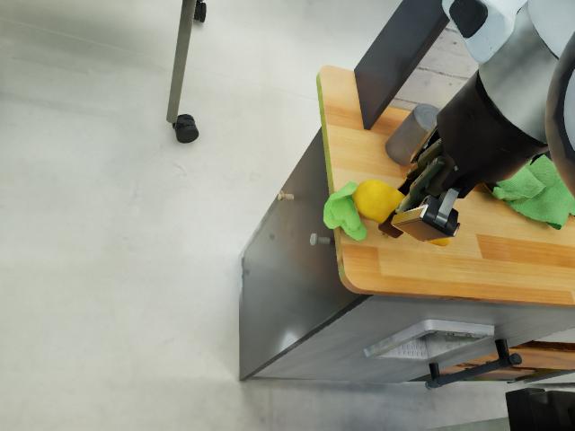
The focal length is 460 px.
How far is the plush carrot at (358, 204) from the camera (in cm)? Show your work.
Actual size: about 5.0 cm
Endpoints: (340, 189), (380, 223)
Size in pixels = sqrt((380 - 340)^2 + (223 - 189)^2) = 52 px
Depth = focal length * actual size / size in pixels = 460 * 5.0 / 52 = 44.2 cm
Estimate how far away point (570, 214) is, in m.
0.60
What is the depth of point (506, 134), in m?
0.30
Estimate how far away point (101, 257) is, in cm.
94.7
